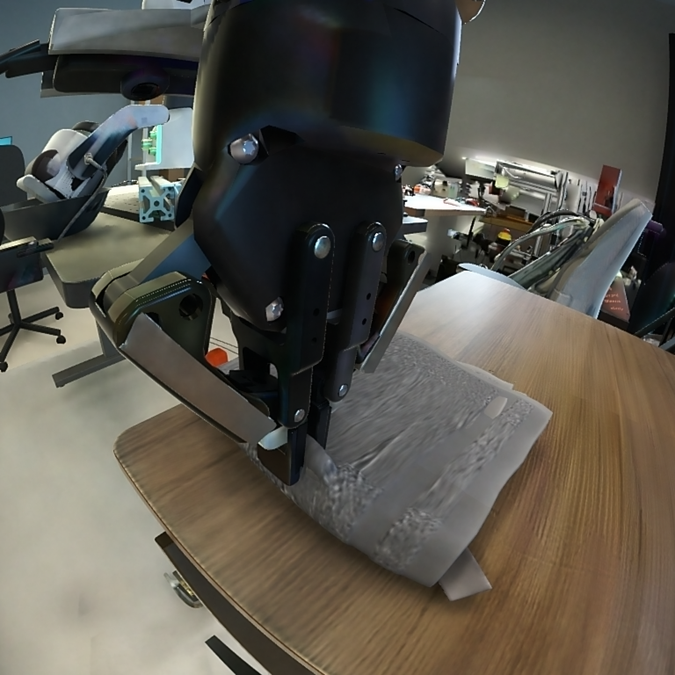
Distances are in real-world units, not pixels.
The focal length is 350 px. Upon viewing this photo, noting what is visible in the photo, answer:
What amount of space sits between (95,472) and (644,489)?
4.106 ft

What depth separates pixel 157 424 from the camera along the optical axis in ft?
0.63

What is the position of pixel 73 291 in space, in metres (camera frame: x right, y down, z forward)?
(-0.190, -0.033, 0.200)

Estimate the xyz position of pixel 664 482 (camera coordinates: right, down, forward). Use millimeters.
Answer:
(257, 113, 170)

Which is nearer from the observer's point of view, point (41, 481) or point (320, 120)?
point (320, 120)

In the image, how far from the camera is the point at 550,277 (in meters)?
0.84

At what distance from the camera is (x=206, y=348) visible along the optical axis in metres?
0.42

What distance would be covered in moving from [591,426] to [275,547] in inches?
10.25

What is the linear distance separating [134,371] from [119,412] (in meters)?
0.28

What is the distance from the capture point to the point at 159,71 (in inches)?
3.77

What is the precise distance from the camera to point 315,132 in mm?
62

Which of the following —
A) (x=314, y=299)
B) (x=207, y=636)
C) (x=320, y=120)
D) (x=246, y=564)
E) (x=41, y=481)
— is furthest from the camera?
(x=41, y=481)

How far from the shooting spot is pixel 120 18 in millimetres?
67

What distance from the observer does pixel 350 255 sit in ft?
0.35

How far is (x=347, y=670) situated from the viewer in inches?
3.47

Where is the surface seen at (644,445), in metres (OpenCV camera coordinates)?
(0.267, 0.094, 0.210)

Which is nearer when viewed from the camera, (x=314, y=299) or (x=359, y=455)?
(x=314, y=299)

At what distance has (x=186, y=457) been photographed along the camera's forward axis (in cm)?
17.5

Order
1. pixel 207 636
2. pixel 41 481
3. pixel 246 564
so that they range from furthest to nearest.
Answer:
pixel 41 481 > pixel 207 636 > pixel 246 564

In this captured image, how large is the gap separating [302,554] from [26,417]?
1.49 metres

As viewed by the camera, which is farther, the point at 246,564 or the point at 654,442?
the point at 654,442

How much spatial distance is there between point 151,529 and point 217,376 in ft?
3.17
